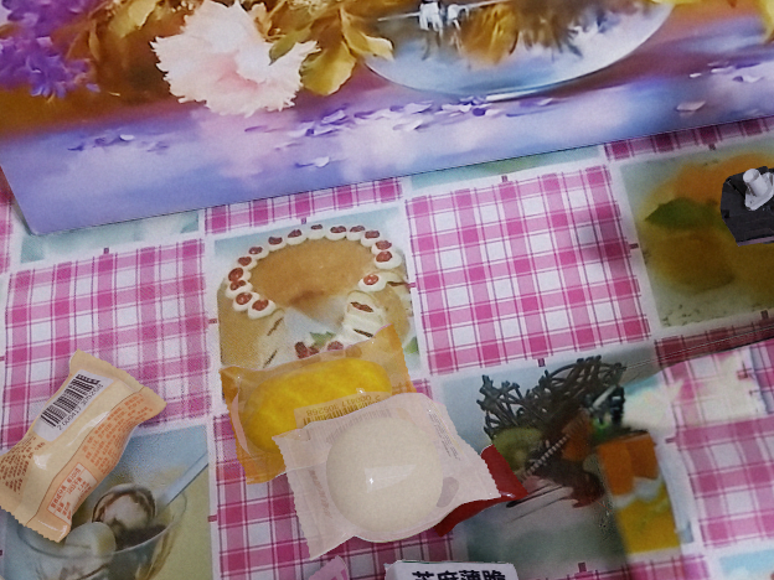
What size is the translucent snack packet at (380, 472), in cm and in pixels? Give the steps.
True span ≈ 9.7 cm
Edges: (294, 501), (468, 444)
Span in the image = √((468 − 294)² + (501 − 444)²) = 183 px
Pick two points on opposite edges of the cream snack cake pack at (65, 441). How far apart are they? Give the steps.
True span ≈ 9.9 cm
Edges: (11, 513), (121, 369)
Span in the image = √((121 − 11)² + (513 − 369)²) = 181 px
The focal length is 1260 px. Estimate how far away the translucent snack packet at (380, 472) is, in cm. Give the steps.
Depth = focal length × true span ÷ span in the image = 1260 × 9.7 ÷ 183 = 66.8 cm
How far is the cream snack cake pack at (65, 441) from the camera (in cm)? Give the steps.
Depth = focal length × true span ÷ span in the image = 1260 × 9.9 ÷ 181 = 68.9 cm
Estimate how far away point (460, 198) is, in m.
0.767
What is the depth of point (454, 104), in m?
0.744
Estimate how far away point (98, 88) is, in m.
0.726
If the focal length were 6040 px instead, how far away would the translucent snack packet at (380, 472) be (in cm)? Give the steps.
Depth = focal length × true span ÷ span in the image = 6040 × 9.7 ÷ 183 = 320.2 cm
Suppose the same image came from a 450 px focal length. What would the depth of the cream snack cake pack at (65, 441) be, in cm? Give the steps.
Depth = focal length × true span ÷ span in the image = 450 × 9.9 ÷ 181 = 24.6 cm
